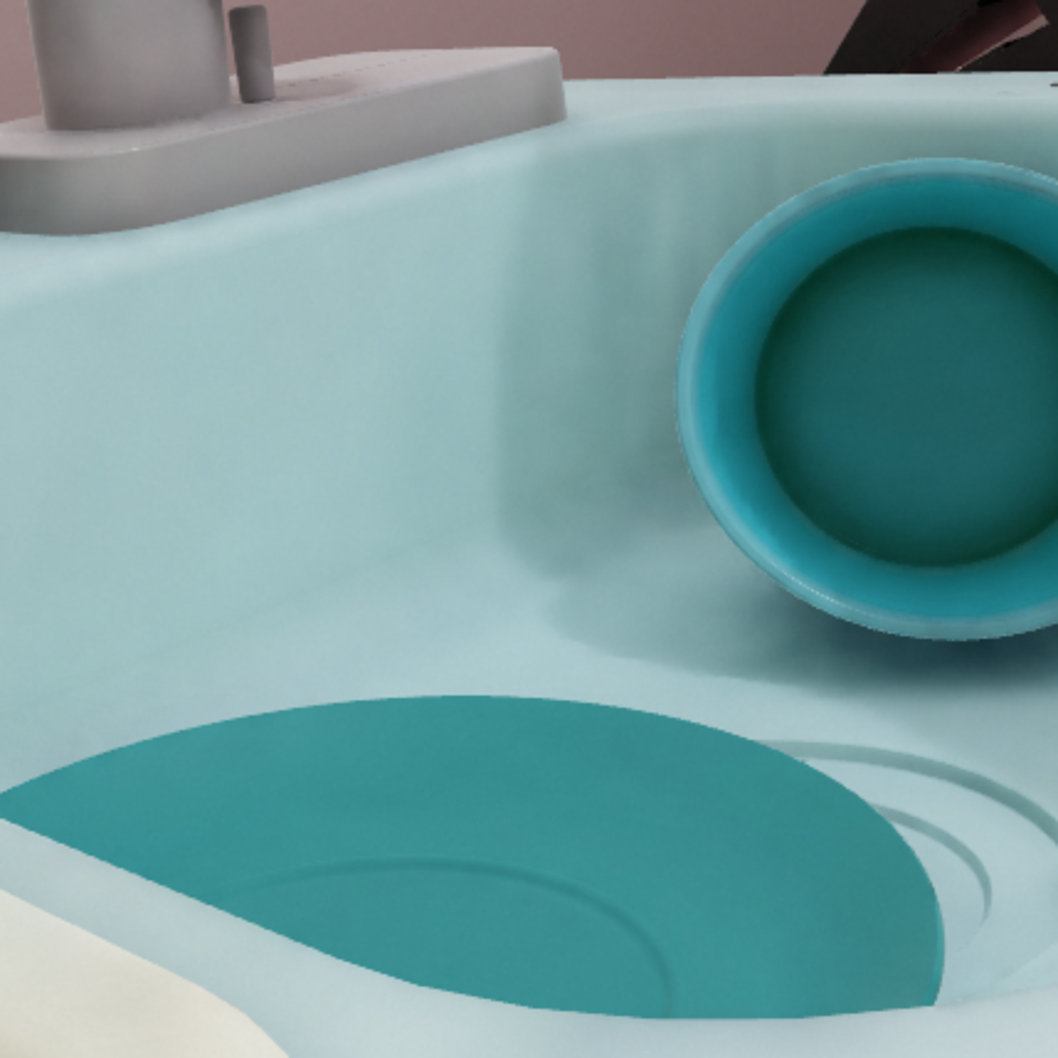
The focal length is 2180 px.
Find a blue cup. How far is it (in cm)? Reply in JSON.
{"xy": [987, 403], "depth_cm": 27.6}
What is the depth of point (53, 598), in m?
0.25
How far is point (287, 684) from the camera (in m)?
0.27
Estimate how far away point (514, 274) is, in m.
0.30
